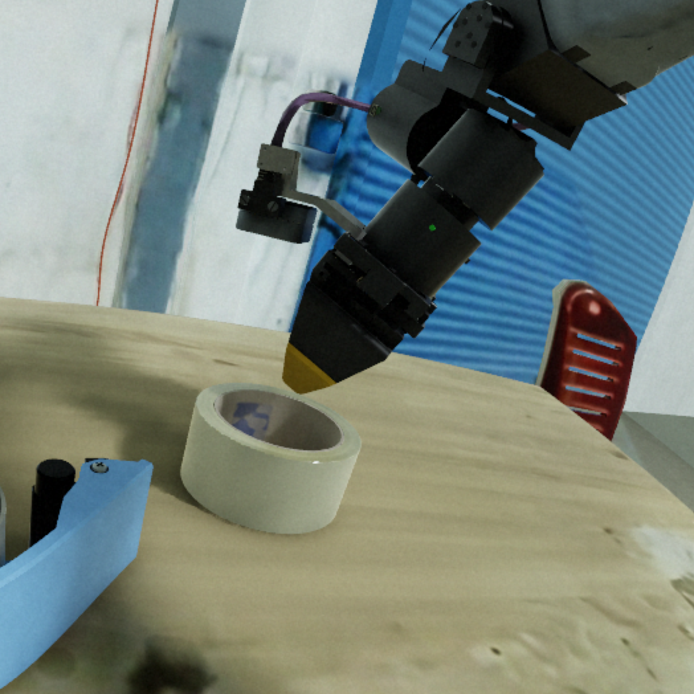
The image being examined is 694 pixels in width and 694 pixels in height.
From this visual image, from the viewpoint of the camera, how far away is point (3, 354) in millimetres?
461

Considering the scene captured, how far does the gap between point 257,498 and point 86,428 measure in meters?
0.139

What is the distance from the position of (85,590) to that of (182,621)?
1.88 inches

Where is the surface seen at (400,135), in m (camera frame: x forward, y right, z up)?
(0.387, 0.037, 0.135)

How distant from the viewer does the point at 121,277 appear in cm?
192.4

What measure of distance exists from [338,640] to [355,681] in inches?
1.02

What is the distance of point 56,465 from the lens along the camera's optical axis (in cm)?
23.8

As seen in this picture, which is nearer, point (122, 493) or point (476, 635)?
point (122, 493)

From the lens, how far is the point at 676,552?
1.715 ft

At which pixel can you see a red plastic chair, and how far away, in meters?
(590, 314), 1.562 meters

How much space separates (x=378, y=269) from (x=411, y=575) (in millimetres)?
172

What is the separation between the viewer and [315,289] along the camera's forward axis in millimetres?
351

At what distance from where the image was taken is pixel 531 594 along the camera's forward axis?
1.205 ft

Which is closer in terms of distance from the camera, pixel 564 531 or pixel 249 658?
pixel 249 658

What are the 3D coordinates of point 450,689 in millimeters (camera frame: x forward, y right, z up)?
(261, 55, -156)

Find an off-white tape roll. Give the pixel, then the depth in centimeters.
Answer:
[250,470], 32.4 centimeters

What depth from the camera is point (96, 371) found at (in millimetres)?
478

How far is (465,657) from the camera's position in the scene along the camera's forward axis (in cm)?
28.7

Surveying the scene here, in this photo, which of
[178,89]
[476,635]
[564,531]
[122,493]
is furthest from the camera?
[178,89]
